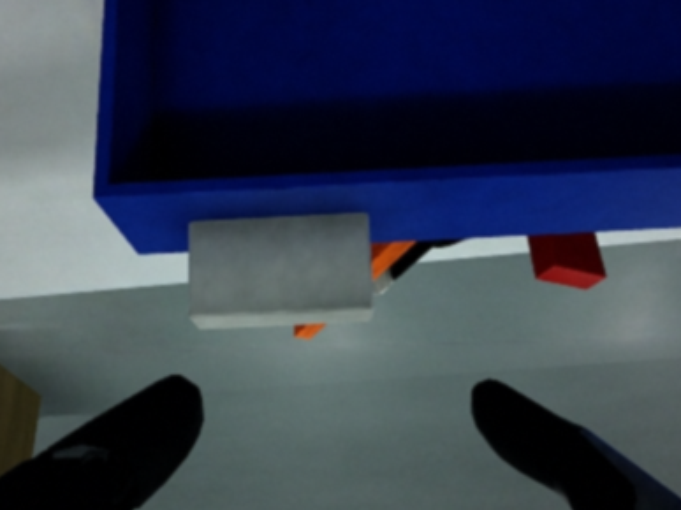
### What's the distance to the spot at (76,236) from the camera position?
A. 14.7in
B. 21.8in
B. 21.8in

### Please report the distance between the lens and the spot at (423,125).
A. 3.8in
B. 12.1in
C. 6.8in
C. 6.8in

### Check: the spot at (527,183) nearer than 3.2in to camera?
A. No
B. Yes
A. No

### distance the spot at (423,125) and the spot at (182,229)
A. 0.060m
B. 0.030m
A. 0.060m

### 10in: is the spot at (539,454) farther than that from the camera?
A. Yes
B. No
B. No

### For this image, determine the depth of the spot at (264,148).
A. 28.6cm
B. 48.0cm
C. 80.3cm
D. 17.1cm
D. 17.1cm

